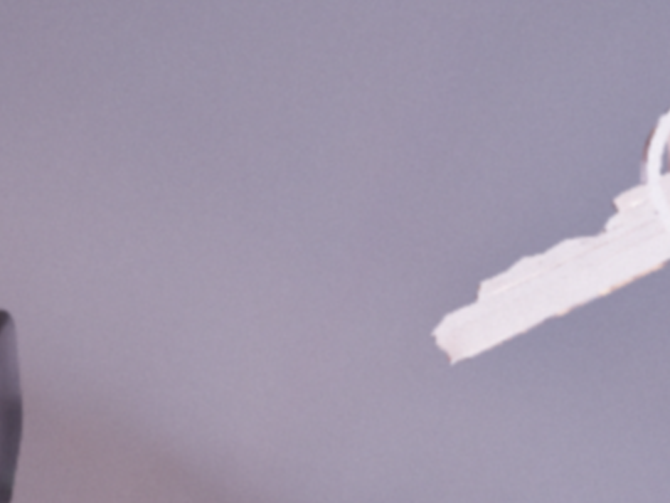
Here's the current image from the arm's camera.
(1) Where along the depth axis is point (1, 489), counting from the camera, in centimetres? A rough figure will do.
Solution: Around 10 centimetres
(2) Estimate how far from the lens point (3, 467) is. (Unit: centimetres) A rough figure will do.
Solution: Around 10 centimetres
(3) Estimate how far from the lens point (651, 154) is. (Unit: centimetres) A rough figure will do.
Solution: Around 18 centimetres
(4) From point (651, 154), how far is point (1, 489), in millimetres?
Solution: Around 104 millimetres
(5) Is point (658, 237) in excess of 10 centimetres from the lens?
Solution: Yes
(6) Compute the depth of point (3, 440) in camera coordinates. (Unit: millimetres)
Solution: Around 105 millimetres
